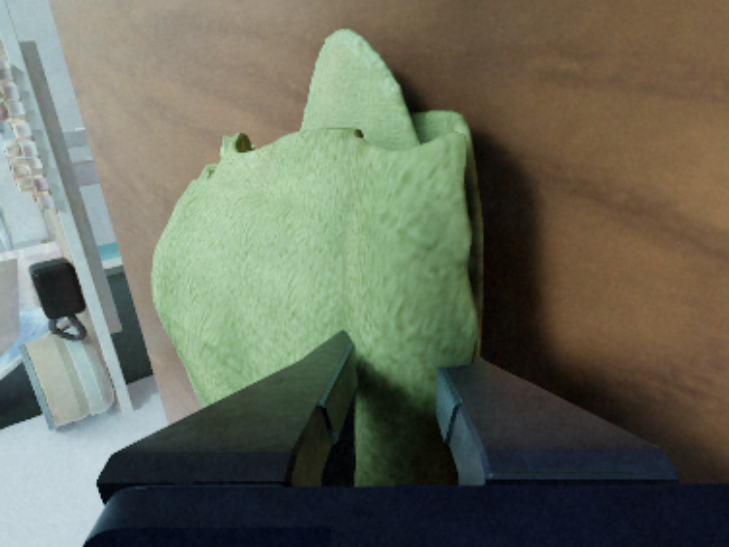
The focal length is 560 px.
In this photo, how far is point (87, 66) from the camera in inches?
18.00

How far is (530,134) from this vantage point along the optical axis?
127mm

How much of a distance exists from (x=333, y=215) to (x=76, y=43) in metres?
0.428

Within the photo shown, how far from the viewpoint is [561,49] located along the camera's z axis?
115 millimetres

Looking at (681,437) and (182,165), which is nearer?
(681,437)

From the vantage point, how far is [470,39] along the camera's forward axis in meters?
0.135

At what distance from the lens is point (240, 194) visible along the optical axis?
0.167m

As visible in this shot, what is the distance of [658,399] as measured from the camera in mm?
116

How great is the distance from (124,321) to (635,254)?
5.056 ft

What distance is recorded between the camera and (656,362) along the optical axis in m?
0.114

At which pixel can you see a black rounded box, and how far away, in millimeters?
[58,290], 961 millimeters

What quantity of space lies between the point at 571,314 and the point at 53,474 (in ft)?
3.393

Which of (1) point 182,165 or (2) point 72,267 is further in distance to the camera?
(2) point 72,267

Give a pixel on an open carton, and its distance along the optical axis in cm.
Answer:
[10, 271], 101.1 cm

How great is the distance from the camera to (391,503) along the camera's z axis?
5.4cm

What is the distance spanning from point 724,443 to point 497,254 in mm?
66

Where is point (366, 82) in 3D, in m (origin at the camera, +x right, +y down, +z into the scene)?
(0.001, -0.047, 0.144)

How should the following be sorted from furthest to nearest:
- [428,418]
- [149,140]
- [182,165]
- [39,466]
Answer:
[39,466] > [149,140] > [182,165] > [428,418]

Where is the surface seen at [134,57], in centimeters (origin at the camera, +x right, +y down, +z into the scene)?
(-13.4, -12.6, 35.3)
